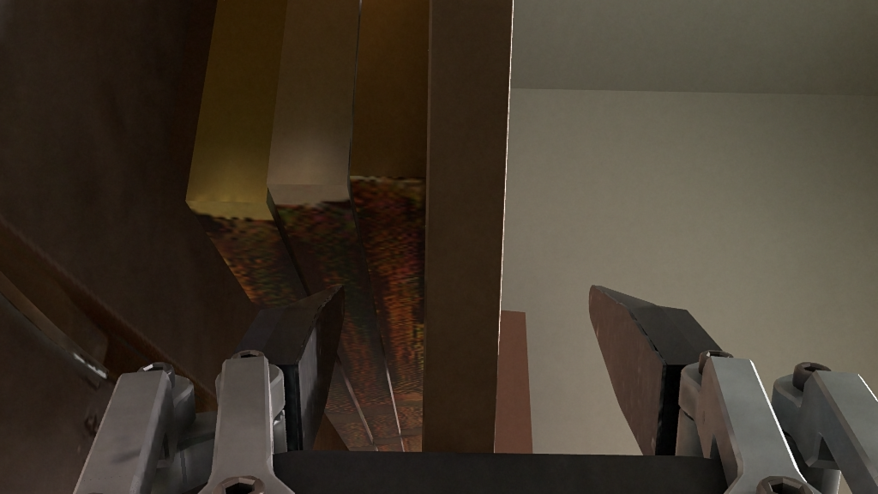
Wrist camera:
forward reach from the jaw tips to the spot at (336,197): 0.022 m.
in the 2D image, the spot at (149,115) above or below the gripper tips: Above.
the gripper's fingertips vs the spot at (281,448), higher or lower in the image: Higher.
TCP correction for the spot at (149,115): Left 0.143 m, up 0.023 m.
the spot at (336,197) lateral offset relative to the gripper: Left 0.033 m.
